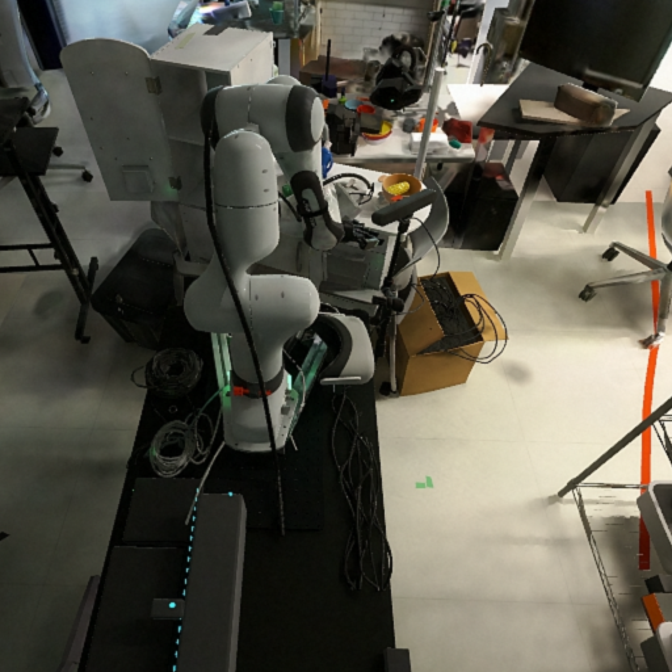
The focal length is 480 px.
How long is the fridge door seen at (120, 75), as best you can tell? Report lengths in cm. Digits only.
51

